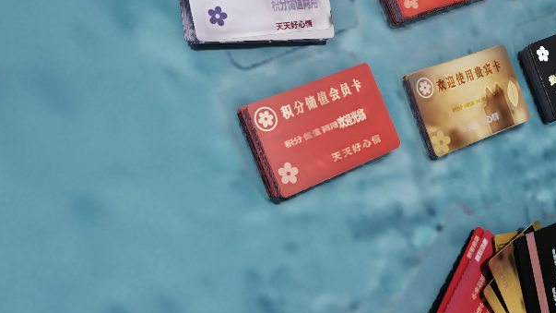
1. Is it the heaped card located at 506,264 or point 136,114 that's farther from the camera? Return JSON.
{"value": "heaped card located at 506,264"}
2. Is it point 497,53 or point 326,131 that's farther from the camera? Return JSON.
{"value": "point 497,53"}
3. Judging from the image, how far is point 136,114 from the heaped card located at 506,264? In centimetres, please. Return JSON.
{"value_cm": 24.1}
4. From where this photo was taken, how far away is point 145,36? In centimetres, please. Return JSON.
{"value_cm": 34.2}
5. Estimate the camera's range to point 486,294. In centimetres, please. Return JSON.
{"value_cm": 38.7}
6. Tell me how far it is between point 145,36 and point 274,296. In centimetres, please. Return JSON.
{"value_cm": 15.7}
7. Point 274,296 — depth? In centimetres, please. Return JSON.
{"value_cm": 34.8}
